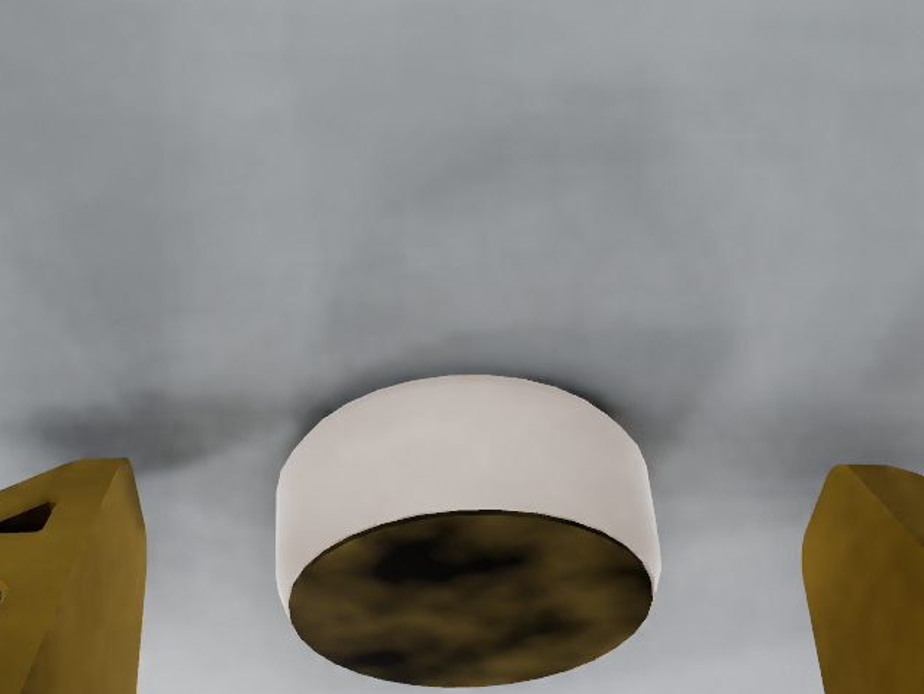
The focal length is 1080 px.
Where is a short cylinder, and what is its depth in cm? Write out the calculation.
Location: (482, 588)
Endpoints: (275, 531), (656, 531)
Apparent size = 656 − 275 = 381 px
True size ≈ 3.3 cm
Depth = focal length × true size ÷ apparent size = 1080 × 3.3 ÷ 381 = 9.4 cm
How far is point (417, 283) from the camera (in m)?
0.09
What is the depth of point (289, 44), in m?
0.07
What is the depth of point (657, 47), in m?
0.07
